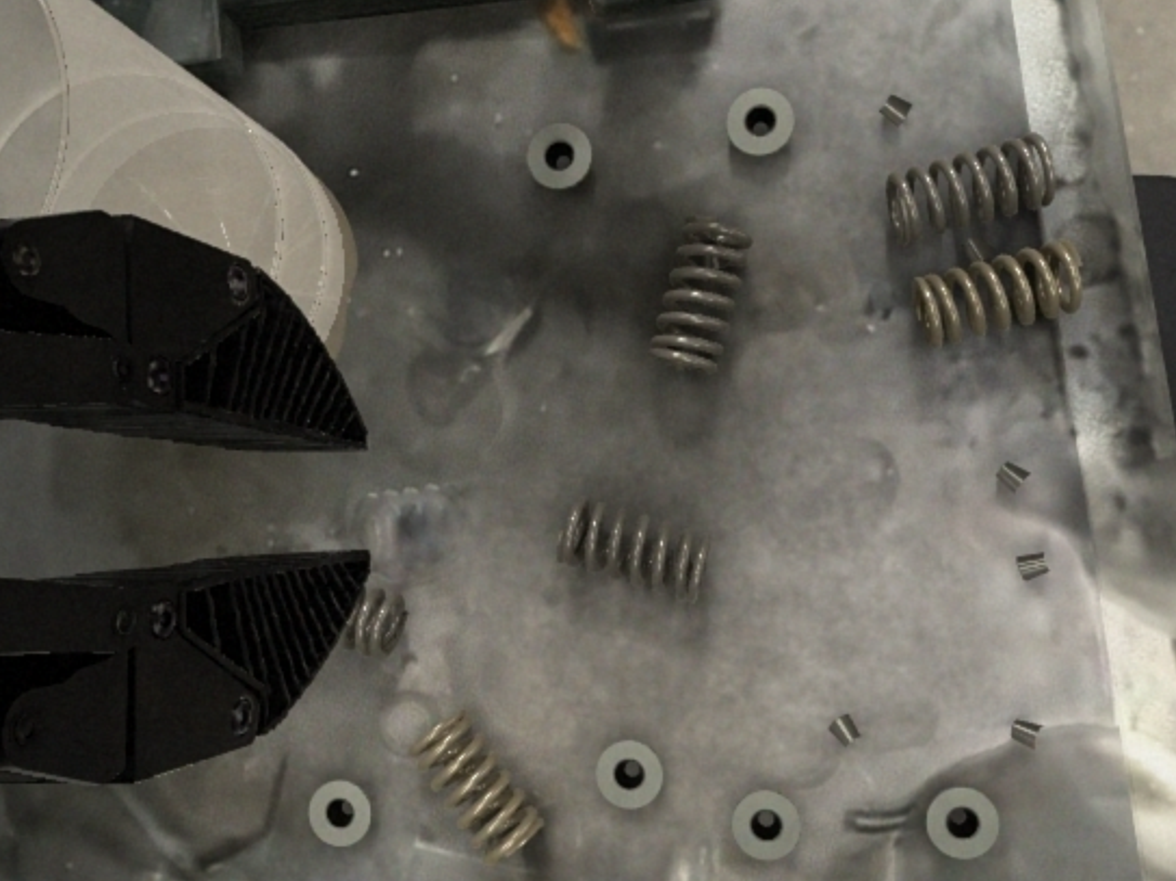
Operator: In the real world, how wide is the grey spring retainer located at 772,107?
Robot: 25 millimetres
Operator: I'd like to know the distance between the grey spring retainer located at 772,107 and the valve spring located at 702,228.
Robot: 57 millimetres
